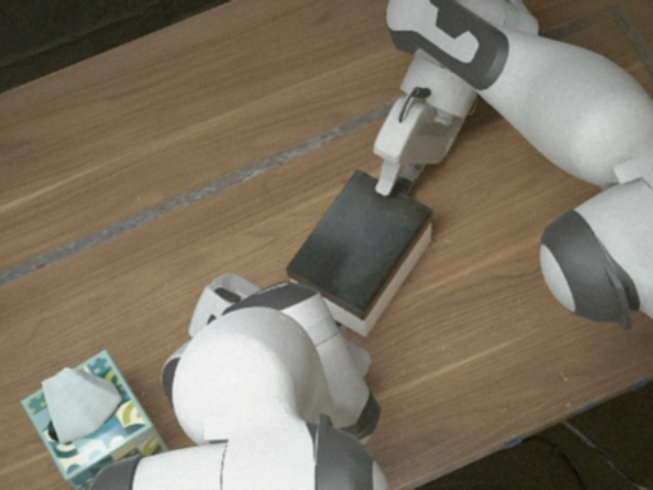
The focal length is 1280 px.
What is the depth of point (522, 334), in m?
1.578
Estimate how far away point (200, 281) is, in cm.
163.9
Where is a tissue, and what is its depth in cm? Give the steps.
Location: (74, 394)
Endpoints: (49, 412), (116, 386)
Size in pixels = √((116 - 49)² + (412 - 386)²) = 72 px
Physical size ≈ 8.2 cm
Distance = focal length × physical size / size in pixels = 1280 × 8.2 / 72 = 145.8 cm
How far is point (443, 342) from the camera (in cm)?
158.1
